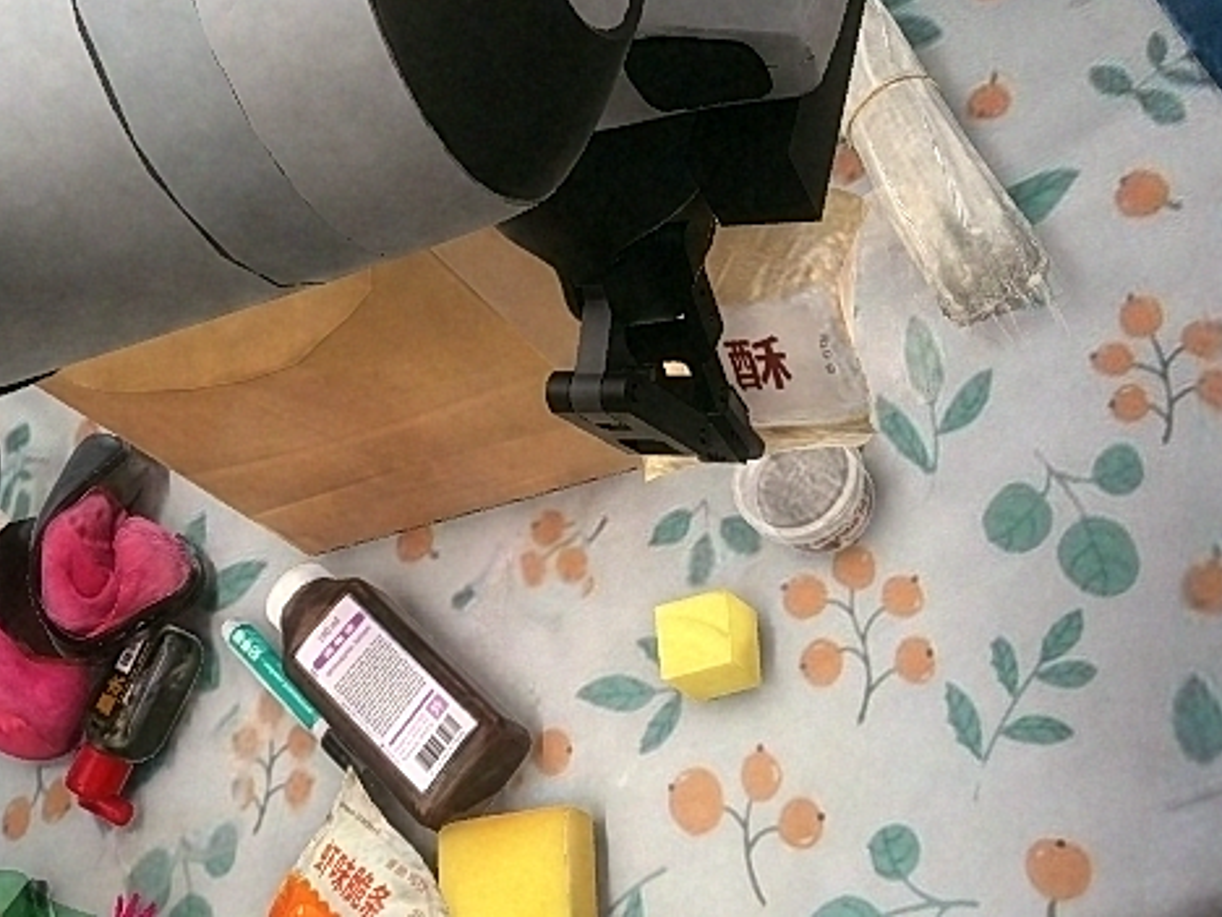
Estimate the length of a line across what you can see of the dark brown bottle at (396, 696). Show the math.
Actual span ≈ 6.3 cm
Opposite edges: (347, 747), (443, 650)
Apparent span = sqrt((443 - 347)^2 + (747 - 650)^2) = 136 px
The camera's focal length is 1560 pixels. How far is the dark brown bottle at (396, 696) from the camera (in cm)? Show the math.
Depth = focal length * actual span / apparent span = 1560 * 6.3 / 136 = 72.3 cm
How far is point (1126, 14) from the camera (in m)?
0.76
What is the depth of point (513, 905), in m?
0.67
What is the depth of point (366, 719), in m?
0.74
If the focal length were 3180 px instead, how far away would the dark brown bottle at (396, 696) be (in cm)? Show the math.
Depth = focal length * actual span / apparent span = 3180 * 6.3 / 136 = 147.3 cm
